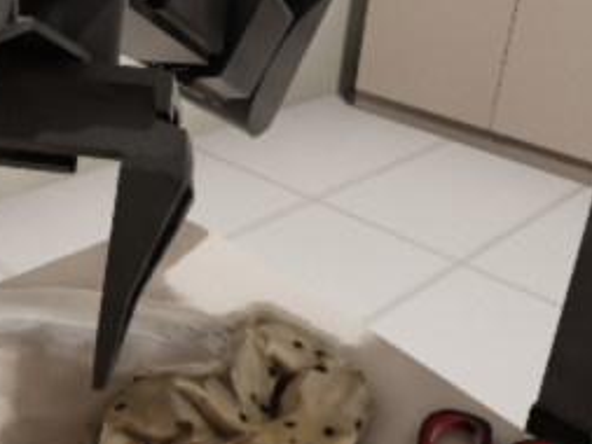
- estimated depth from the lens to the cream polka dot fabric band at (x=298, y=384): 19 inches
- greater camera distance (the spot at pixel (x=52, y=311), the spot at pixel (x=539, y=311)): the spot at pixel (x=539, y=311)
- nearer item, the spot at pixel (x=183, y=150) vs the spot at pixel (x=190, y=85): the spot at pixel (x=183, y=150)
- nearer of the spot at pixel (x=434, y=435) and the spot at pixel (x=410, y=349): the spot at pixel (x=434, y=435)
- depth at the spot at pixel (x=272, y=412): 18 inches
